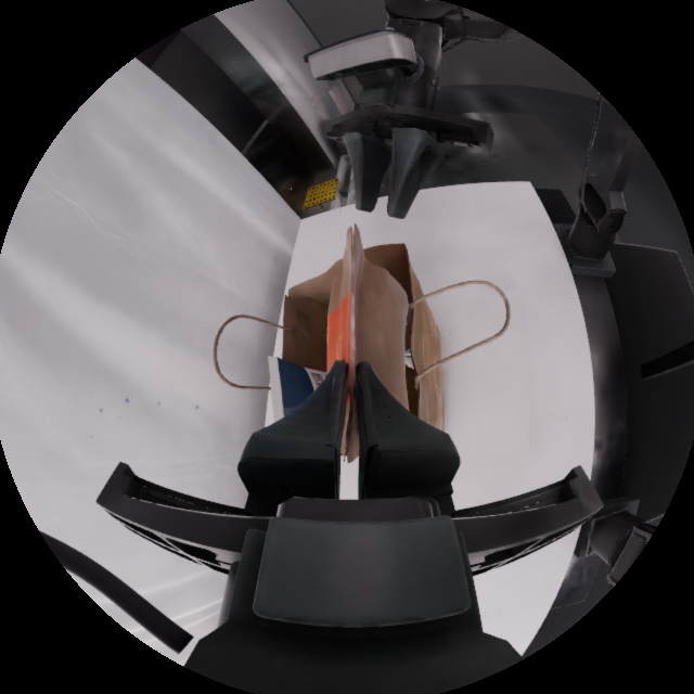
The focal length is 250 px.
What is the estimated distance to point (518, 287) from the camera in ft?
1.303

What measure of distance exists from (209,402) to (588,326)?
2.860ft

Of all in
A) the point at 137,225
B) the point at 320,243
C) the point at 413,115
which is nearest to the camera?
the point at 413,115

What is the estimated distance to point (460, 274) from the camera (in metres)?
0.458

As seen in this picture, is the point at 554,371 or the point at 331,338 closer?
the point at 331,338

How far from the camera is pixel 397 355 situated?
0.165 meters

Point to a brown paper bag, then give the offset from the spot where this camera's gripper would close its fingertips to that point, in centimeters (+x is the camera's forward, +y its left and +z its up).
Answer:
(425,355), offset (14.2, -8.3, 0.6)

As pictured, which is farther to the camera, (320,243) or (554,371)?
(320,243)

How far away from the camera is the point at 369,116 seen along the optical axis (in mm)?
138

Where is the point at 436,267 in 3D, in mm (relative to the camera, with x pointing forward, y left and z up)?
(485, -190, 170)

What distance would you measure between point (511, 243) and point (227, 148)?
0.786m

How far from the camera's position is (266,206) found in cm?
68.5

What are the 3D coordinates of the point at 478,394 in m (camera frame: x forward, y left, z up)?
(0.386, -0.231, -0.083)

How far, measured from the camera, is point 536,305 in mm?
374

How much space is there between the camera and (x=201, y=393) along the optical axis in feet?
1.675

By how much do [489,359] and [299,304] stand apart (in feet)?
1.103

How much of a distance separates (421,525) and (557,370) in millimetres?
480

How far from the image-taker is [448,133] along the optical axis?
4.86 inches
